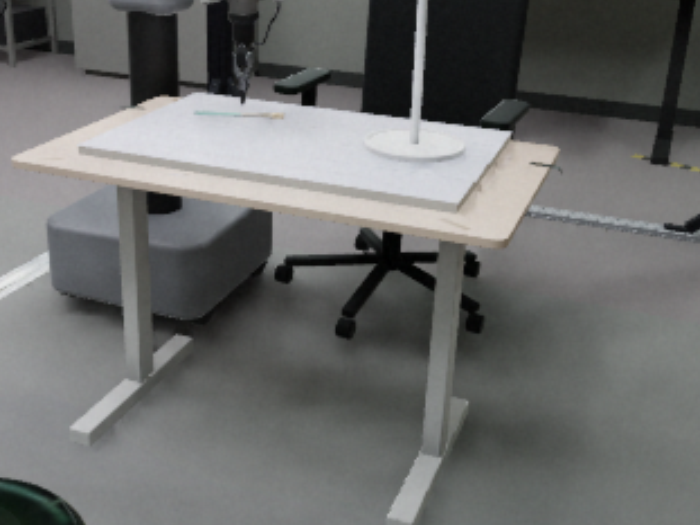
| depth reading for the white hook stand seen at x=440, y=149 (feet) | 6.3 |
| range to pixel x=631, y=465 (feet) | 6.7 |
| viewer distance to pixel x=404, y=330 (feet) | 8.4 |
| pixel x=178, y=426-pixel x=109, y=212 closer to camera | pixel x=178, y=426 |
| viewer distance to pixel x=608, y=212 (feet) | 11.4 |
| pixel x=338, y=469 depth from viewpoint (feet) | 6.5 |
| distance from camera to pixel x=237, y=469 (feet) | 6.4 |
| range the white hook stand seen at x=440, y=149 to pixel x=237, y=469 (feet) | 2.5 |
